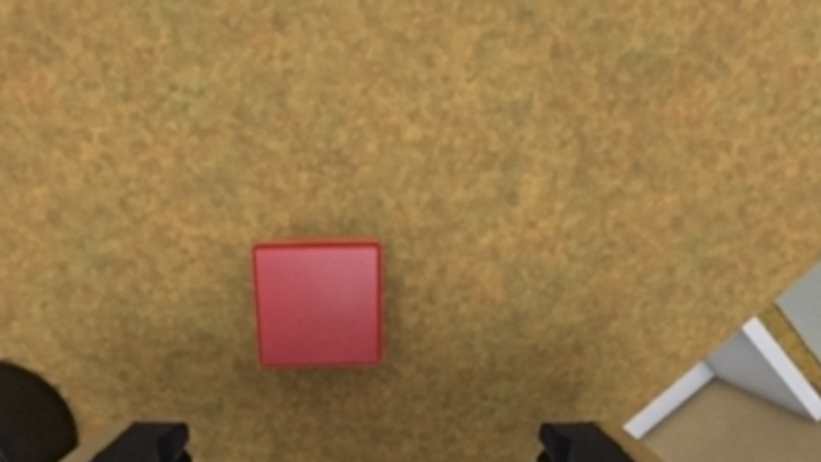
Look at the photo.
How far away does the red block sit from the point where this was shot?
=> 0.093m
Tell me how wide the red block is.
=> 0.035m
